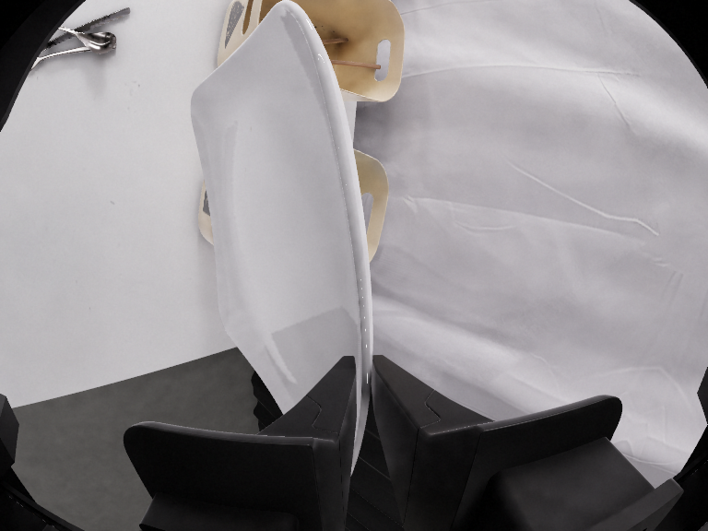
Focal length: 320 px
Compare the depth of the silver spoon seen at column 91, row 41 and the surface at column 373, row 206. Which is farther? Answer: the surface at column 373, row 206
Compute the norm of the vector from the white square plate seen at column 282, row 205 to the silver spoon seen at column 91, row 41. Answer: 0.381 m
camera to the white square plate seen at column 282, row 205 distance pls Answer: 0.143 m
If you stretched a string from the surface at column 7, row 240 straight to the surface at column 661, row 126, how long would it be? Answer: 0.862 m
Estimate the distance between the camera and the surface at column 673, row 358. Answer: 0.298 m
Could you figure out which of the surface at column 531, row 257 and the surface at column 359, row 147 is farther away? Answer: the surface at column 359, row 147
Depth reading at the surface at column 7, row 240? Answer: 0.218 m
